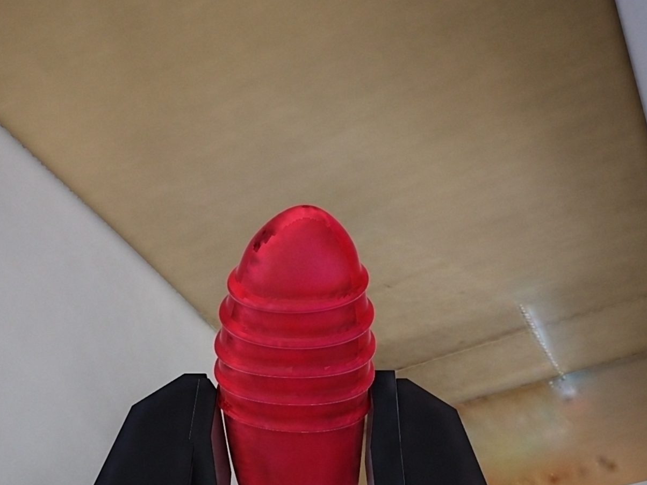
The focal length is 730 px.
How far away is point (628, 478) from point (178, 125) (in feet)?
0.580

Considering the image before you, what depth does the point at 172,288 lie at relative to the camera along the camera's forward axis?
0.236 m

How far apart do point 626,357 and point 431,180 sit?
0.104m

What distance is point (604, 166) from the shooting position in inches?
7.95

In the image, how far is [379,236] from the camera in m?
0.221

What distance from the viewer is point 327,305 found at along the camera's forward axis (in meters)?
0.087

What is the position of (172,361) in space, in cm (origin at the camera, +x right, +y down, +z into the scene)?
(-4.6, 3.6, 22.2)

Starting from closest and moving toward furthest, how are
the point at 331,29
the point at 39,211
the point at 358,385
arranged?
the point at 358,385
the point at 331,29
the point at 39,211

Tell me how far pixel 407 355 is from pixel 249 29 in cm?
13.5

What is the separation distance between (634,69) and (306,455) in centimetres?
13.1

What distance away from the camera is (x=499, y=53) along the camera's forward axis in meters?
0.177

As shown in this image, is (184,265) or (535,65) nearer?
(535,65)

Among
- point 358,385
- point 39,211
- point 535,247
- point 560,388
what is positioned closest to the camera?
point 358,385

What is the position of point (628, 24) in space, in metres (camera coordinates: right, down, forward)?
(0.068, -0.048, 0.162)

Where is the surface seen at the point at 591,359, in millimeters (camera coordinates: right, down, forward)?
(93, 40, 253)

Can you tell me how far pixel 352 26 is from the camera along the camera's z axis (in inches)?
6.71

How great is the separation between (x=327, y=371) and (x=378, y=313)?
15.5 centimetres

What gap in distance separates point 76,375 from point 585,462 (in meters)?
0.164

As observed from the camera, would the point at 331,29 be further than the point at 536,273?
No

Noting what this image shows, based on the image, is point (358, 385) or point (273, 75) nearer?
point (358, 385)

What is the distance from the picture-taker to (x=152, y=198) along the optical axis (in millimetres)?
209

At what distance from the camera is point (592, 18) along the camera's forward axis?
6.70 inches

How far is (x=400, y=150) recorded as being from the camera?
0.198m
